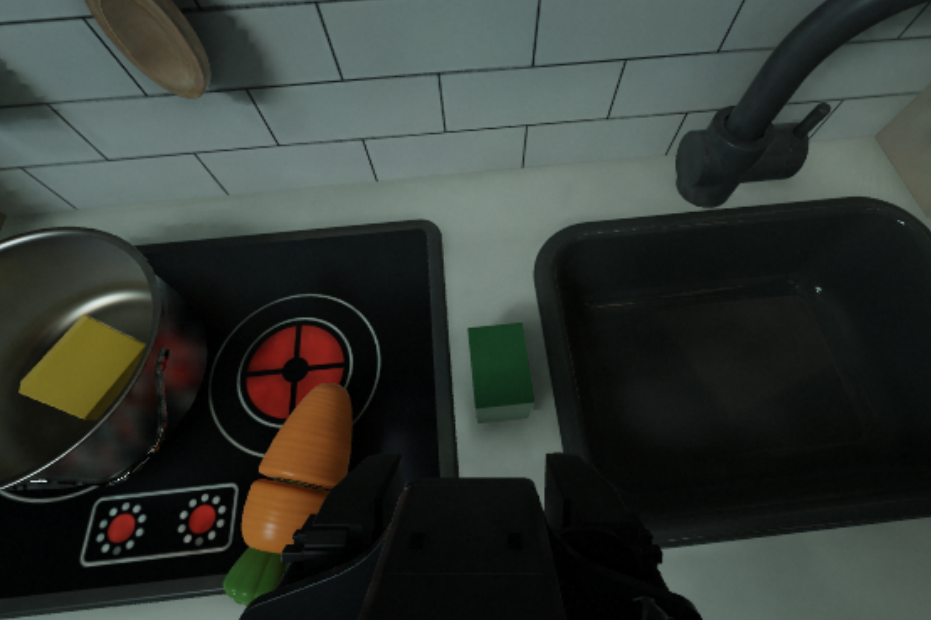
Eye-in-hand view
Determine whether the gripper is lined up with the green block located at <506, 341> to a tolerance of 0.8 in. True or false?
false
Determine whether the gripper is lined up with the carrot located at <325, 417> to a tolerance of 1.4 in. True or false?
false
I'm the arm. In my wrist camera, how far is the wooden spoon located at <172, 63> above or below where I'm pointing? Reply in plain English.
Go 6.3 in up.
